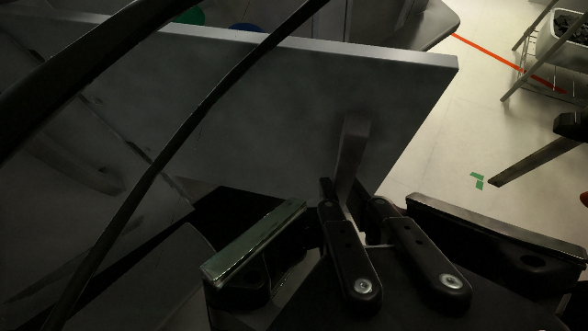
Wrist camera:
Say how far point (131, 154) is from point (377, 122).
[1] 12.0 centimetres
[2] 23.5 centimetres
2
From this vantage point, how far off is point (511, 65)?
[1] 339.5 centimetres
[2] 210.1 centimetres
[3] 130.0 centimetres
[4] 548.6 centimetres
3
I need the actual distance from point (558, 35) to point (345, 146), not the on-screen one.
[1] 166.7 centimetres
[2] 85.9 centimetres
1
Tell me the depth offset from point (322, 61) to point (558, 35).
[1] 150.8 centimetres
[2] 67.2 centimetres
[3] 100.7 centimetres
[4] 44.8 centimetres
3
